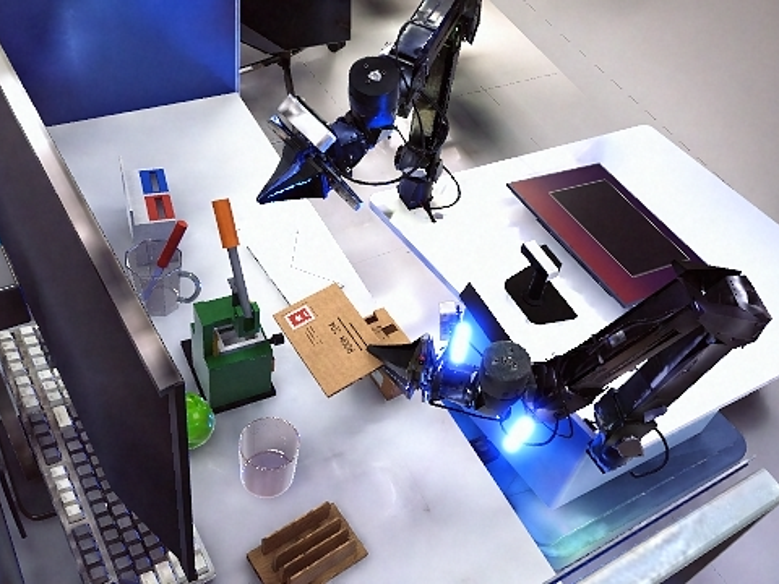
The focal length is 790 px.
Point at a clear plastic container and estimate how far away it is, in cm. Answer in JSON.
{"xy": [266, 464], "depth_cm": 108.2}
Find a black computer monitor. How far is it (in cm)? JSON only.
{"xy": [51, 266], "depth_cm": 69.6}
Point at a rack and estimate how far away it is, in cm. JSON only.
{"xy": [325, 553], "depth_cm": 100.6}
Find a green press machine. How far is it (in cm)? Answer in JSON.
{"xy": [239, 372], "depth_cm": 108.4}
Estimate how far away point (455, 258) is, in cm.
143.0
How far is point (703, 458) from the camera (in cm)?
198.2
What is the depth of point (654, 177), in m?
1.703
